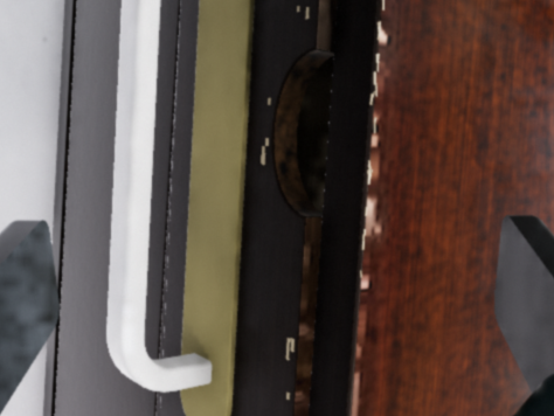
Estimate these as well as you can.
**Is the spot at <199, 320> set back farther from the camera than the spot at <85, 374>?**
No.

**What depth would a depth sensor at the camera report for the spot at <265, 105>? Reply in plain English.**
Measured from the camera, the spot at <265, 105> is 202 mm away.

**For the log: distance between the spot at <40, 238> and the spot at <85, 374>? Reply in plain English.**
The estimated distance from the spot at <85, 374> to the spot at <40, 238> is 200 mm.

